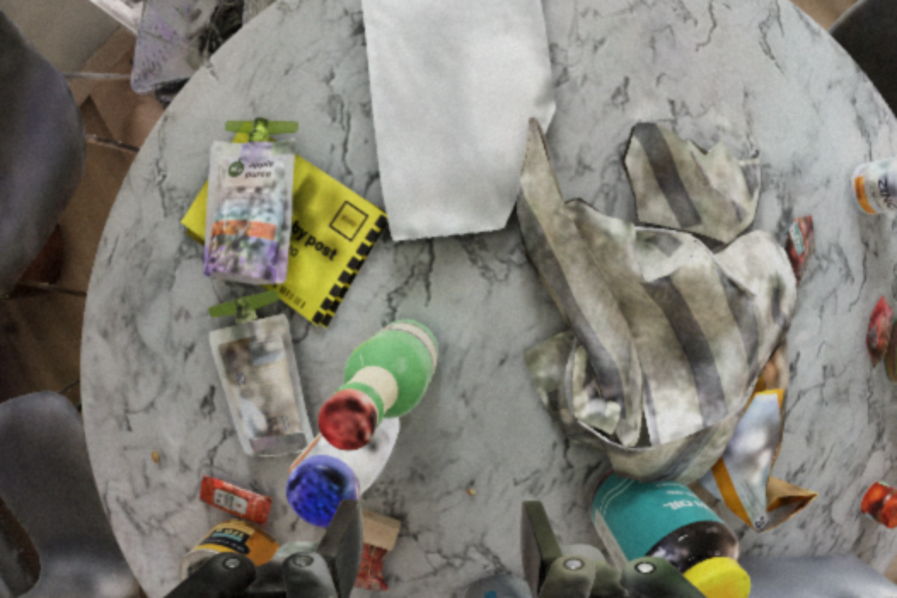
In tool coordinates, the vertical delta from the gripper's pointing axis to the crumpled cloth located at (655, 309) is six centimetres up.
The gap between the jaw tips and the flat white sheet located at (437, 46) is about thirty-three centimetres.
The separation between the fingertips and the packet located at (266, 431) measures twenty-four centimetres.
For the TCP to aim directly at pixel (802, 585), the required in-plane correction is thirty-four centimetres right and twenty-two centimetres down.
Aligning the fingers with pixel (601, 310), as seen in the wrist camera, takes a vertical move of six centimetres up.
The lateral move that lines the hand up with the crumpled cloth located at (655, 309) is fifteen centimetres right.
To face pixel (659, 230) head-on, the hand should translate fifteen centimetres right and eleven centimetres up.
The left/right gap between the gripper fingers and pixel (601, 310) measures eleven centimetres right.
